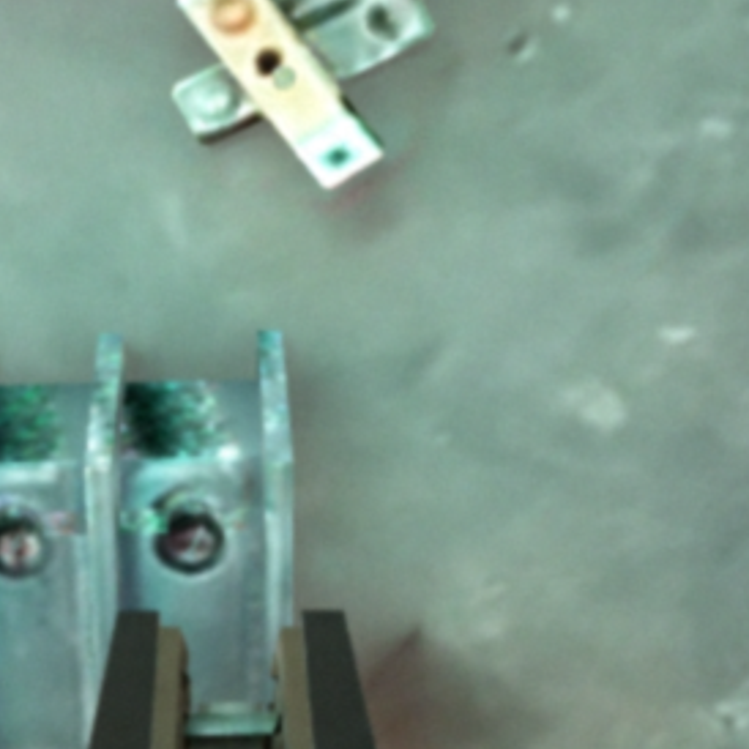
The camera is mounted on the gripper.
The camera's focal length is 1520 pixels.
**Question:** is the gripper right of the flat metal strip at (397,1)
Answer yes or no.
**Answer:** No

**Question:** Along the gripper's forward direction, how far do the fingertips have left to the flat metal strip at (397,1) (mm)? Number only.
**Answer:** 48

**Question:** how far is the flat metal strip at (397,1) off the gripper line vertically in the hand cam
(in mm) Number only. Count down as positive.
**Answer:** -61

